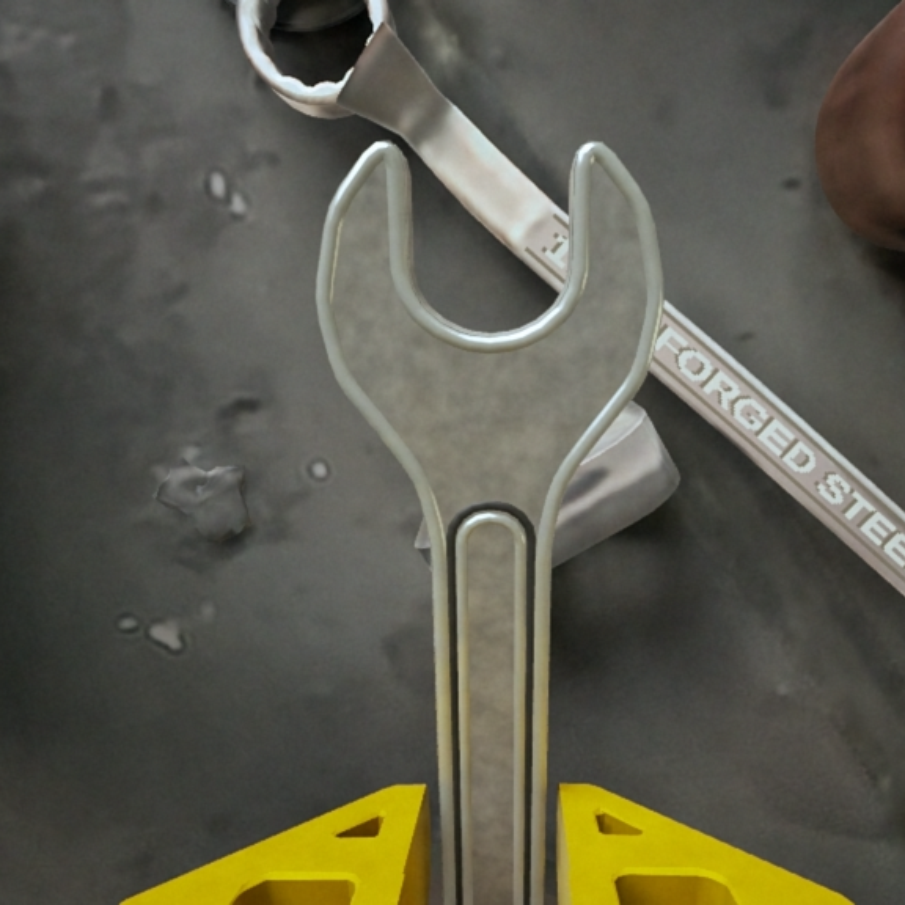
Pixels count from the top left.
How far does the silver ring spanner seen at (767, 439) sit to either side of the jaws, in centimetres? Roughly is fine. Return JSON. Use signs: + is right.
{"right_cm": 5}
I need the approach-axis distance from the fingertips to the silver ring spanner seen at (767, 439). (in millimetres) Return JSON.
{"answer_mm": 63}
